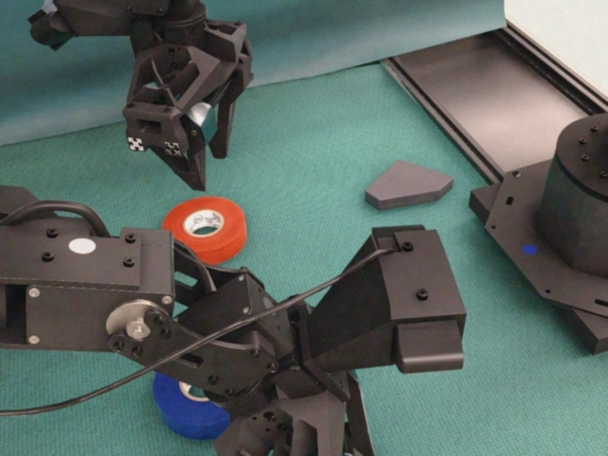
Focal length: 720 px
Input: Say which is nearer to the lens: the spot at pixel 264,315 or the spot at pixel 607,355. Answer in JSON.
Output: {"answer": "spot at pixel 264,315"}
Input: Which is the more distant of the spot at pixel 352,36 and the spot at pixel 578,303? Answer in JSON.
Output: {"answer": "spot at pixel 352,36"}
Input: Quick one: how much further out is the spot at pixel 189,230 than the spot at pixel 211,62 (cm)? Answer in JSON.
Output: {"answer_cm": 12.5}
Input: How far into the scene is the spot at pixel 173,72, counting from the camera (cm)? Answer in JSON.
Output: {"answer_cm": 55.0}
